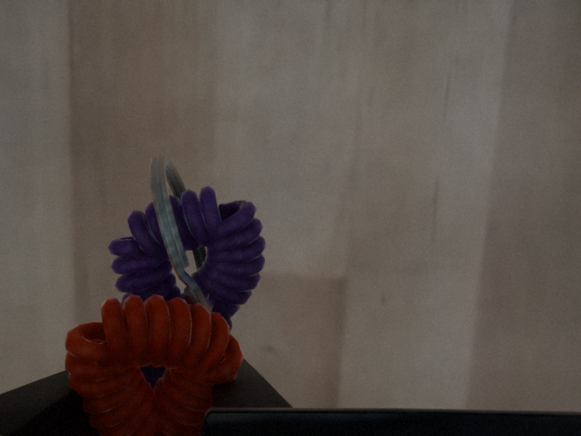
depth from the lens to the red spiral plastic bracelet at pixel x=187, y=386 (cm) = 8.5
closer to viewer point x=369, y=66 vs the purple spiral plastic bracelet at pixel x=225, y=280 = purple spiral plastic bracelet at pixel x=225, y=280
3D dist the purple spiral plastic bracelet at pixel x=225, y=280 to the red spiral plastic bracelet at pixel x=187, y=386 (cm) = 1.8
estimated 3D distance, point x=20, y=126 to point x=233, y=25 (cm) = 7.7
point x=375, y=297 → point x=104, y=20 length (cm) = 12.8
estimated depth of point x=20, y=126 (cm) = 20.1
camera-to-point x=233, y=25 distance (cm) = 19.6
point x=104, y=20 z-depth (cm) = 19.5
